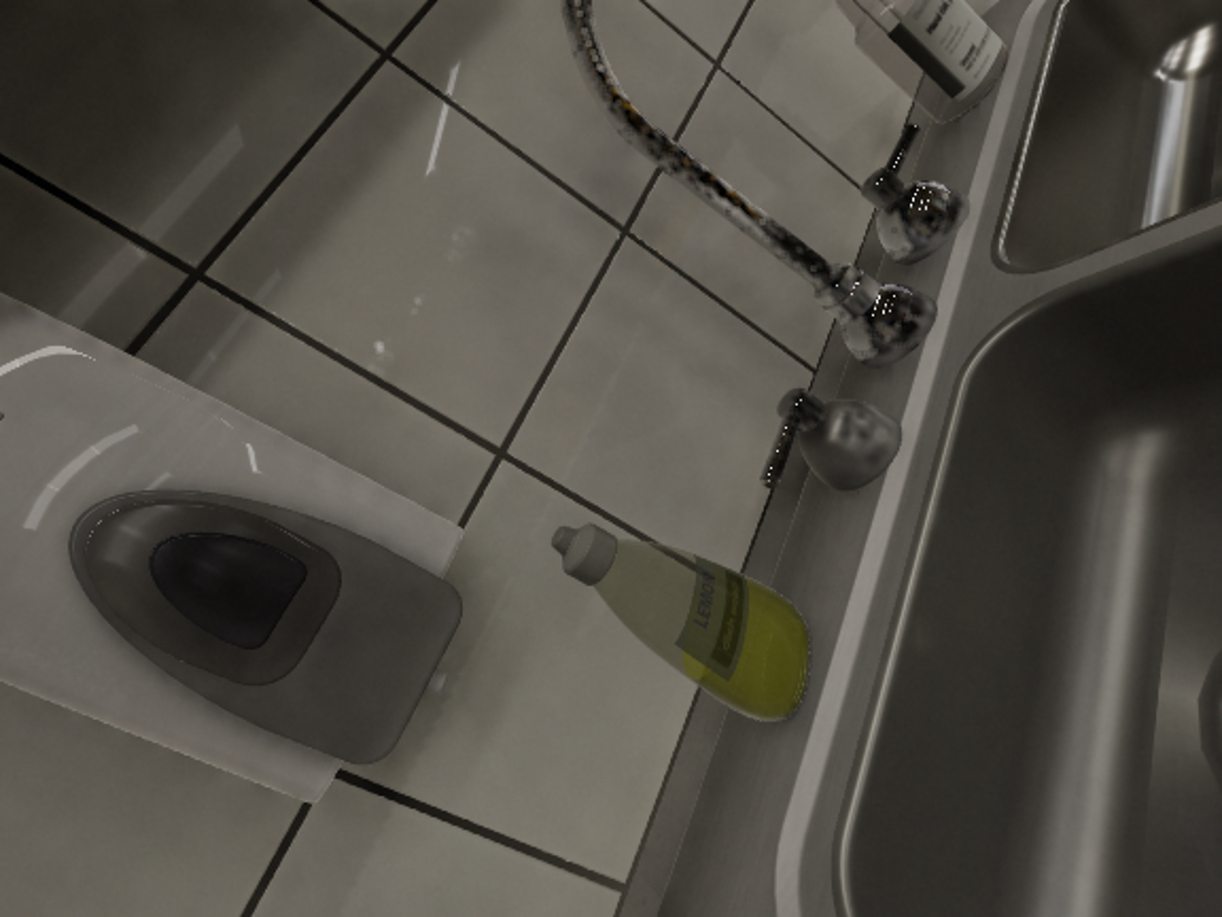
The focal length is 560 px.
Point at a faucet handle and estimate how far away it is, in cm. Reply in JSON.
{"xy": [885, 189], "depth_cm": 41.2}
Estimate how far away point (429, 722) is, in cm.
32.6
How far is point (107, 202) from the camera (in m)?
0.309
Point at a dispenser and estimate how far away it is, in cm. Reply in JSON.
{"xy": [323, 623], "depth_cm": 21.7}
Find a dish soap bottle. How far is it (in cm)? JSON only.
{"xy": [679, 608], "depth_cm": 29.0}
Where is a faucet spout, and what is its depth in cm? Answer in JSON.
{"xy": [584, 20], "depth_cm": 31.4}
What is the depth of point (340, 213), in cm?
35.4
